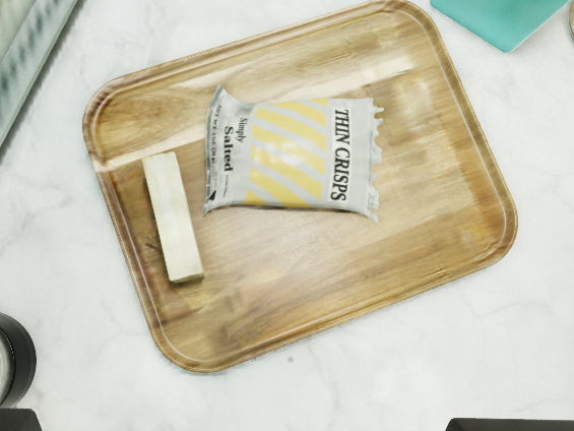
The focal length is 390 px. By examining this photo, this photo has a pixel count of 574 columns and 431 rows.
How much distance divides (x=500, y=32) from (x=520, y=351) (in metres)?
0.347

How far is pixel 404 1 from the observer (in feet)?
1.579

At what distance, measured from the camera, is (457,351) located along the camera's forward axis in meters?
0.409

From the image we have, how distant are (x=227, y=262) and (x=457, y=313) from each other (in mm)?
248

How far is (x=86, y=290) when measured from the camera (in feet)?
1.205

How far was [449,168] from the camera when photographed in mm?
447

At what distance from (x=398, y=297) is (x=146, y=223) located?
263 millimetres

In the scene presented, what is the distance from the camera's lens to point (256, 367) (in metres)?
0.374

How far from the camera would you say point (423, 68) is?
472mm

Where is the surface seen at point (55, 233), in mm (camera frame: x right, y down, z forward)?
(-236, 21, 377)

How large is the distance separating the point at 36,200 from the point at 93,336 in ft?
0.497

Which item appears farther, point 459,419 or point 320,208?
point 320,208

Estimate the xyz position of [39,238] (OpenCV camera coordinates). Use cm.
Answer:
(-25.2, 2.6, 37.3)

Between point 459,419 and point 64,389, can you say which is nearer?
point 459,419

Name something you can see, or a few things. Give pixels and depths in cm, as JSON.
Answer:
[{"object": "butter", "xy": [174, 192], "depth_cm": 35.8}]

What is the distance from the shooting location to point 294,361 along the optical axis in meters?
0.381

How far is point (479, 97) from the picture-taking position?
19.18 inches
